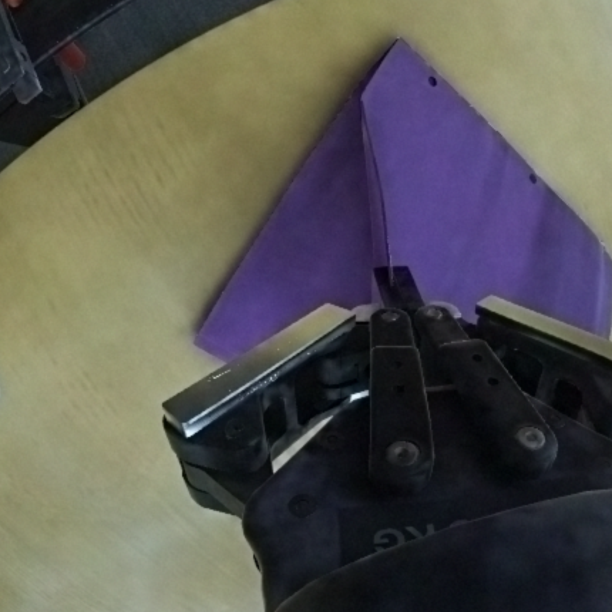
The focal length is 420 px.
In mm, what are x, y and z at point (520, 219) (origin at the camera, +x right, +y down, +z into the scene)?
(150, -59, 266)

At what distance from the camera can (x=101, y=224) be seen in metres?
0.24

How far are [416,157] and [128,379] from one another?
9.22 inches

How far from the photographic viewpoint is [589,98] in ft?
0.90

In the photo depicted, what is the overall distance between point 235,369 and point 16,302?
22.9 cm

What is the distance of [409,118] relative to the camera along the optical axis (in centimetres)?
23.0

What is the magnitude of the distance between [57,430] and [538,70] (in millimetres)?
461

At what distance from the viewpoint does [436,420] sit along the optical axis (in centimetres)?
8.7

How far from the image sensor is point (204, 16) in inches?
31.88

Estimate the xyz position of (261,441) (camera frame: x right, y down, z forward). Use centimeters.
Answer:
(-0.9, 2.8, 8.4)

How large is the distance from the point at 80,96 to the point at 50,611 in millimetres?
517

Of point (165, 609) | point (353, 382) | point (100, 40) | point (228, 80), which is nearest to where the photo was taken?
point (353, 382)

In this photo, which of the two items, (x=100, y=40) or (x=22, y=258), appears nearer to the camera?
(x=22, y=258)

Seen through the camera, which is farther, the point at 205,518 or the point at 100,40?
the point at 100,40

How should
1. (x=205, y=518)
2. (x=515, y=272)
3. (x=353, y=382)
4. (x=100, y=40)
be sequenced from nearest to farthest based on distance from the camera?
(x=353, y=382), (x=515, y=272), (x=205, y=518), (x=100, y=40)

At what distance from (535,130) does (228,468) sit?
320 millimetres

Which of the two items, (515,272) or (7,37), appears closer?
(7,37)

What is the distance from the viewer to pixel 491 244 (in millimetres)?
251

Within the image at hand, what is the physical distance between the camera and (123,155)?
9.05 inches

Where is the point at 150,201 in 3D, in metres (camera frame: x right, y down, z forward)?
(-0.096, -0.063, 0.241)

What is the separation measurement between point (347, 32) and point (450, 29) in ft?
0.26

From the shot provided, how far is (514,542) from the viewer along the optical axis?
35 mm

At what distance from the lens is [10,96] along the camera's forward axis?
0.37 m
